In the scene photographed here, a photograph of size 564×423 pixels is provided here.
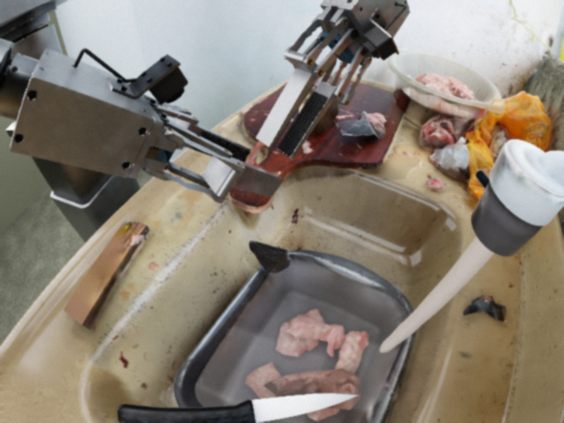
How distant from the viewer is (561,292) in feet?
0.664

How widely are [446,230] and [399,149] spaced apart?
17.5 cm

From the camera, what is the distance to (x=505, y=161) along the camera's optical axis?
89mm

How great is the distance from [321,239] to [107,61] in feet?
5.536

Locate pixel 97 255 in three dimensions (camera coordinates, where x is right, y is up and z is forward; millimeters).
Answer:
(-256, -60, 331)

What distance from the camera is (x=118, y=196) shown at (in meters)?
0.482

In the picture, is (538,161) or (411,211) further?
(411,211)

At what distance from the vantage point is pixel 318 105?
27.0cm

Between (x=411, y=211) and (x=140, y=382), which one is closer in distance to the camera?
(x=140, y=382)

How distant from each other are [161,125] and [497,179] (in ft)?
0.563

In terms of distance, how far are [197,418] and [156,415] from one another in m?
0.043

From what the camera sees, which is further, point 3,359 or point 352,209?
point 352,209

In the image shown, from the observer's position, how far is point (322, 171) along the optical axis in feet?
1.520

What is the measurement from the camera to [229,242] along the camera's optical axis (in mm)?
394

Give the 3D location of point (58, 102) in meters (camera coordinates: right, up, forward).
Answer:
(-0.106, 0.052, 0.097)

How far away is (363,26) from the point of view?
0.222 meters

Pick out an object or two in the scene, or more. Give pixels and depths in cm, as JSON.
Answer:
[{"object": "dark fin", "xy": [482, 301], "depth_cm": 27.1}, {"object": "white tap", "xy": [533, 188], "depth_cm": 7.7}, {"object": "white colander", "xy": [435, 63], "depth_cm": 54.9}, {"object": "brown rectangular block", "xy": [91, 291], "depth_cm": 27.7}, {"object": "whitish crumpled scrap", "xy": [456, 167], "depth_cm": 40.5}]

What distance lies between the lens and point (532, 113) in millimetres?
343
